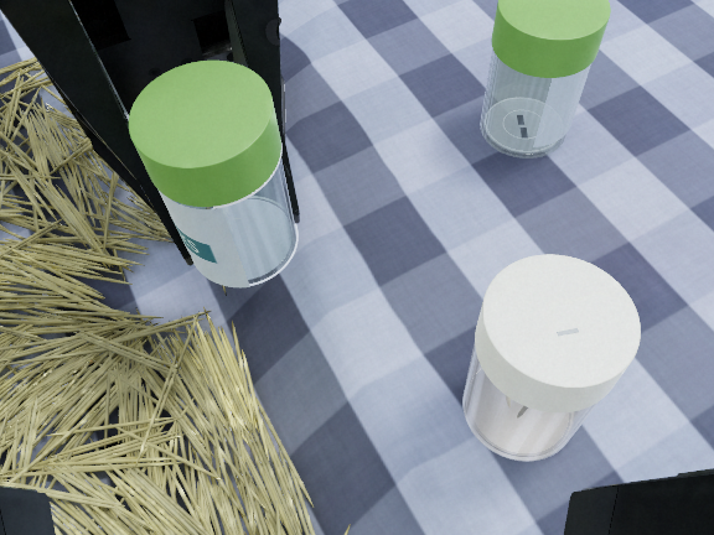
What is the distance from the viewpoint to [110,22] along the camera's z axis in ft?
0.924

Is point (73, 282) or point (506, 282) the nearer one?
point (506, 282)

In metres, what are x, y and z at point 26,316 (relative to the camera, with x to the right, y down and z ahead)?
(-0.171, 0.025, 0.346)

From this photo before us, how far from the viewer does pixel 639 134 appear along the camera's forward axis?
377 millimetres

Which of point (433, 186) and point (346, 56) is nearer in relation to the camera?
point (433, 186)

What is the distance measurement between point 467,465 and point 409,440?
0.025m

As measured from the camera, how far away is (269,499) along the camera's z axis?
0.293 m

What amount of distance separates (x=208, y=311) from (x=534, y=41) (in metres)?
0.202

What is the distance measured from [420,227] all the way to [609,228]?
9.2 cm

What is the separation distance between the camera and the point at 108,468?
30.0cm

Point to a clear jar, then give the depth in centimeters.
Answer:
(534, 440), 25.4 centimeters

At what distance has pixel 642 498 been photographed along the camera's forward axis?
0.091 metres

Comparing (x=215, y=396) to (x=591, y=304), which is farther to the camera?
(x=215, y=396)

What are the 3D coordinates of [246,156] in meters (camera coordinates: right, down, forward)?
(-0.036, -0.036, 0.222)

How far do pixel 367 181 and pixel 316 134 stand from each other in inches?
1.78

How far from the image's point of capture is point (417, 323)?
0.314 meters

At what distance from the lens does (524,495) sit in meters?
0.270

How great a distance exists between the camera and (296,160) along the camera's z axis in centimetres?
37.2

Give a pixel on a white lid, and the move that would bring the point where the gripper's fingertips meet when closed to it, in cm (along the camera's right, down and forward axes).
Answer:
[584, 330], offset (8.1, -1.5, 11.0)
